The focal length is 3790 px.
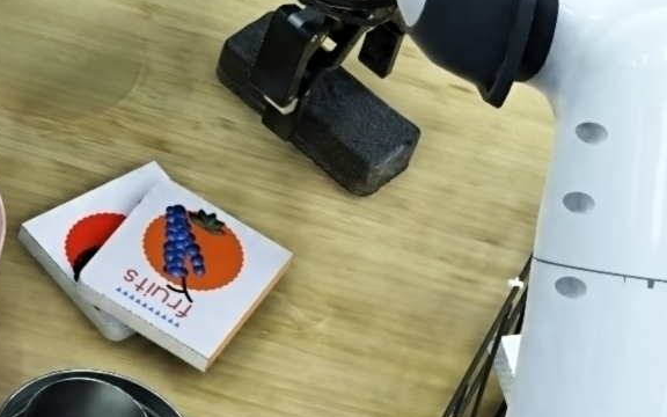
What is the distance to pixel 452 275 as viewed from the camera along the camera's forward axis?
2241 mm

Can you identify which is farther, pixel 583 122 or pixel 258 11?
pixel 258 11

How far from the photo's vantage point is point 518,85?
2358mm

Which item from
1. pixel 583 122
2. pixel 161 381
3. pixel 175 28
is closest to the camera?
pixel 583 122

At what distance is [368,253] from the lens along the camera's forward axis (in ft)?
7.336

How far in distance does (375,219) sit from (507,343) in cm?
15.7

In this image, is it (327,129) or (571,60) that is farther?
(327,129)

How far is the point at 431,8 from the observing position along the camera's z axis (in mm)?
1583

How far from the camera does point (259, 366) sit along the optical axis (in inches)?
85.00

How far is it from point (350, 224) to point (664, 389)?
755mm

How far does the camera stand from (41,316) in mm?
2142

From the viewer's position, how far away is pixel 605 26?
5.091ft

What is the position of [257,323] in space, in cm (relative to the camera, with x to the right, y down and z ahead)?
(-4.4, 6.6, 217.9)

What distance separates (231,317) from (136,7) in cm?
26.4

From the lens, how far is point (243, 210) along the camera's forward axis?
223.3 cm

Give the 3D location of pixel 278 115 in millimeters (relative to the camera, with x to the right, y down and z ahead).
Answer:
(-32, -55, 2218)

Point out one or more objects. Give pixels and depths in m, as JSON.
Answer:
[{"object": "black wire holder", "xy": [482, 378], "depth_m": 2.128}, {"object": "white book", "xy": [163, 271], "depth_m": 2.149}]

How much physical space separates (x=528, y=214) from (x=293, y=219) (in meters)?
0.150
